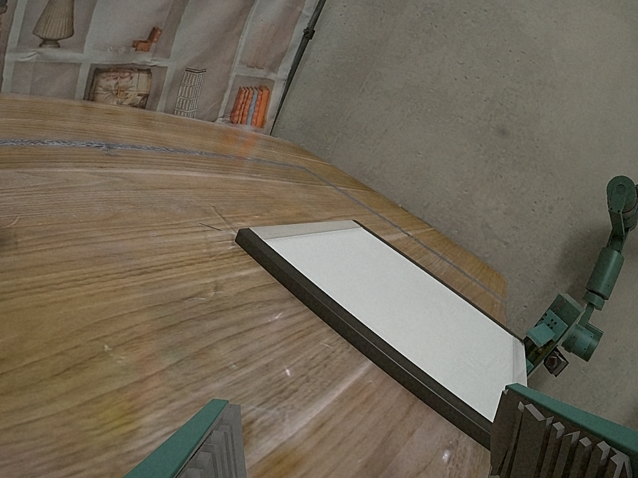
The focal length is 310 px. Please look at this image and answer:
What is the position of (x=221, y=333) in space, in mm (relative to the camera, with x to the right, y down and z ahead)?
(-53, 52, 161)

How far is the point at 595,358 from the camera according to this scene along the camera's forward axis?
1.667 ft

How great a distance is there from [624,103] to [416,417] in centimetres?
82.3

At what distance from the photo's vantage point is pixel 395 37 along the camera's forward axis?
736 millimetres

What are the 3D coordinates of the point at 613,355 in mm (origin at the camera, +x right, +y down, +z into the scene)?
(706, 280, 481)

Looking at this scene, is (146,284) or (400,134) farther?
(400,134)

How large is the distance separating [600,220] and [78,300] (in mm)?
846

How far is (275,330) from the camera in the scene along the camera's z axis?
0.602ft

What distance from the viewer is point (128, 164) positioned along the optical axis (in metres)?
0.291

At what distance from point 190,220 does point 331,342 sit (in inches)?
6.08

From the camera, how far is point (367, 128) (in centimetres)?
81.1

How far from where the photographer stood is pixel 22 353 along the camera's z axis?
3.31 inches

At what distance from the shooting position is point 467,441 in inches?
6.11

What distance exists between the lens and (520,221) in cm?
61.6

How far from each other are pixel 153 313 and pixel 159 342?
2.0 cm

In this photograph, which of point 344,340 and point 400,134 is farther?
point 400,134

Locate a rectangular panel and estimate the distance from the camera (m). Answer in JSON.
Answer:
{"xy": [407, 304], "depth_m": 0.269}

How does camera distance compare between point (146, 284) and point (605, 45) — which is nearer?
point (146, 284)
